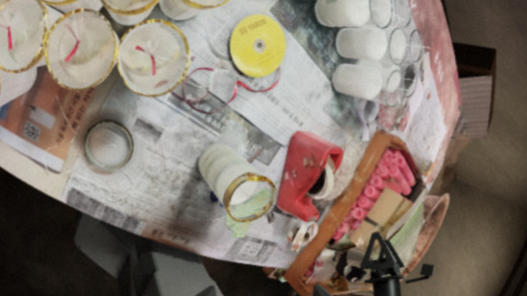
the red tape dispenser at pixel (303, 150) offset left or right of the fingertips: right by 6.5 centimetres
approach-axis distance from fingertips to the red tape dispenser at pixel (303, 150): 40.6 centimetres
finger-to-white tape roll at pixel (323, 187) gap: 39.7 centimetres
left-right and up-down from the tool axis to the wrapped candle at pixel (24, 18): left by 23.3 centimetres, then up by 19.7 centimetres
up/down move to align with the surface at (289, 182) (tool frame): down by 6.3 centimetres
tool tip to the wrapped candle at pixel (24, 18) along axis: 2.5 centimetres
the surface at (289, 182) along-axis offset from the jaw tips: 43.0 centimetres
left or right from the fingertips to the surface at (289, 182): right
